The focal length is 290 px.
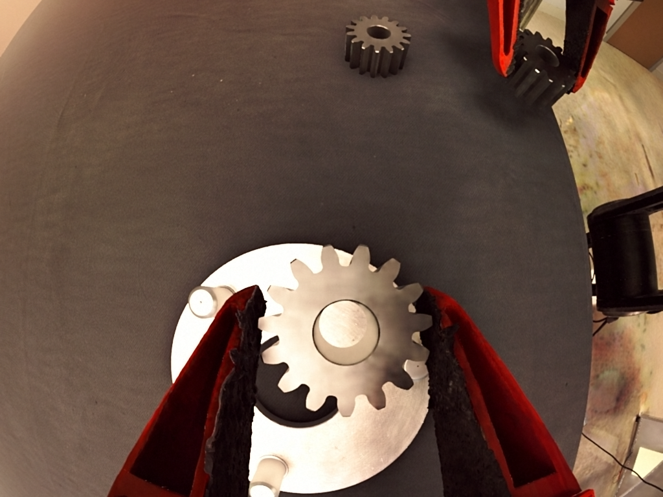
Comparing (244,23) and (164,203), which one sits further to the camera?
(244,23)

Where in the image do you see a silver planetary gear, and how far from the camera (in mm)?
(303,335), 65 mm

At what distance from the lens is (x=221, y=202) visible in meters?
0.155

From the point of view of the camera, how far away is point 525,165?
16.1cm

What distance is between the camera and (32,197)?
0.522ft

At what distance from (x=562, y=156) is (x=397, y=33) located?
0.148 m

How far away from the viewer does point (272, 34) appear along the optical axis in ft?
0.590

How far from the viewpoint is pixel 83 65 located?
0.185 meters

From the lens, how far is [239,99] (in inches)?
6.62

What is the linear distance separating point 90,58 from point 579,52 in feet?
1.355

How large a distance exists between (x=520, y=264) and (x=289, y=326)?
5.83 inches

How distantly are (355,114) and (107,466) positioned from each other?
0.979ft

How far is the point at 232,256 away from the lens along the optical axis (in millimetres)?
150

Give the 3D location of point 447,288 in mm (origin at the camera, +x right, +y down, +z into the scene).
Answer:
(62, 21, 147)

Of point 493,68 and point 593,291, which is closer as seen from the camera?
point 493,68

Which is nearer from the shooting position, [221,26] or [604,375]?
[221,26]

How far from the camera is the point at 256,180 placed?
0.158m

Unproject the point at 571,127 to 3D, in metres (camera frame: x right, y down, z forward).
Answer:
(1.379, -0.698, 1.182)
